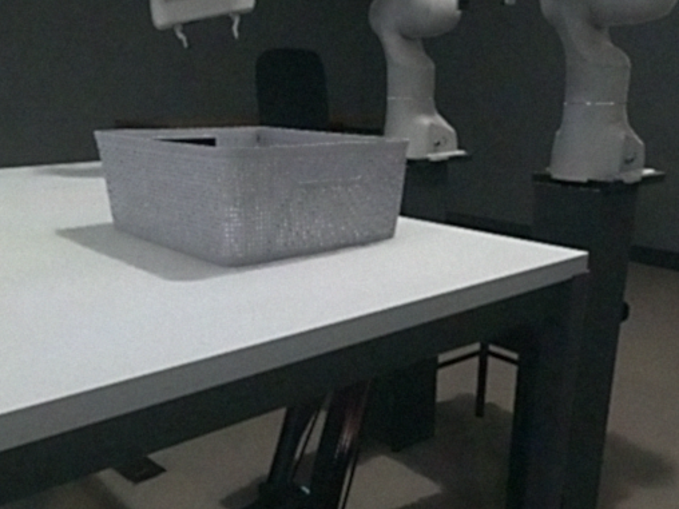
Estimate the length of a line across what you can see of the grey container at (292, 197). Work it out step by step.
Real size ≈ 38.5 cm
Edge pixels: (109, 200), (400, 194)
Size in the image = √((400 - 109)² + (200 - 194)²) = 291 px
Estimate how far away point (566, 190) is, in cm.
139.3
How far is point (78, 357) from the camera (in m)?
0.539
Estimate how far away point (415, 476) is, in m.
1.828
